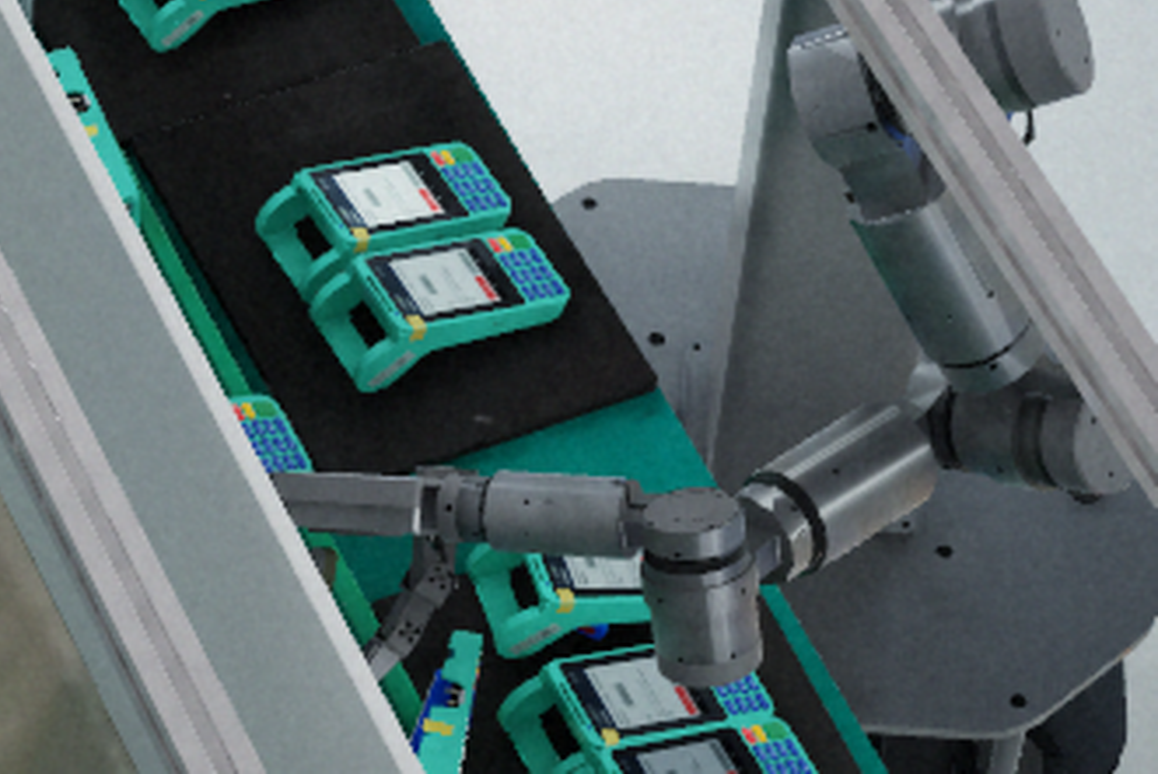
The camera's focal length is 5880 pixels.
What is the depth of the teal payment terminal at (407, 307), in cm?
422.5
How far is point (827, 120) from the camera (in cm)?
355.8
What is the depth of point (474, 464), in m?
4.091
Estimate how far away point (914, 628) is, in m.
4.386
